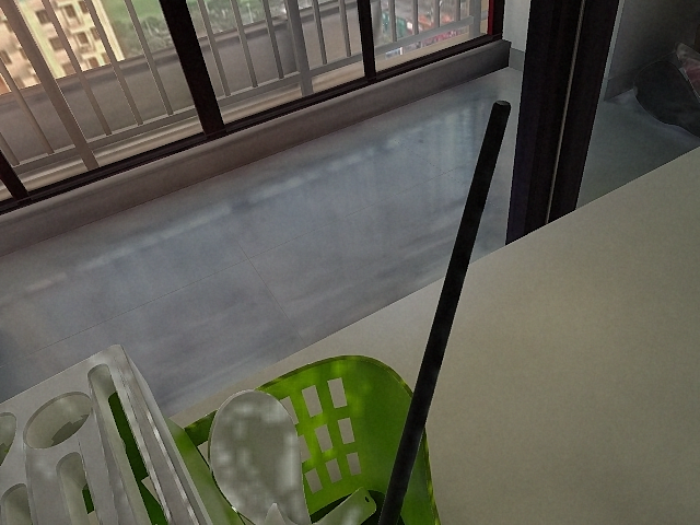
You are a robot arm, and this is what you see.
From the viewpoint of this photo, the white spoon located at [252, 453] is 0.227 meters away.
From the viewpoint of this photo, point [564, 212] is 0.835 meters away.
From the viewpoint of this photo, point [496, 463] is 0.319 meters away.
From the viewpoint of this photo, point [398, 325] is 0.415 meters away.
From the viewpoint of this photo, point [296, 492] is 0.234 meters away.
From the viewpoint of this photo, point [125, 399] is 0.154 meters away.
